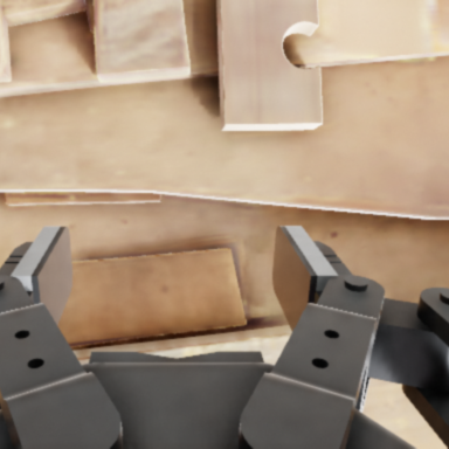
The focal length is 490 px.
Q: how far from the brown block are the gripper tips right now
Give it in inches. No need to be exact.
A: 4 inches
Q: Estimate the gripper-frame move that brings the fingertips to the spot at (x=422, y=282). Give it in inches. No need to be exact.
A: right 5 inches, down 2 inches, forward 4 inches
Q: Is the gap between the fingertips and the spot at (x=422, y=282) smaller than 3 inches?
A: no
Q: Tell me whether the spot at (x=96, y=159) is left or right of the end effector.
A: left
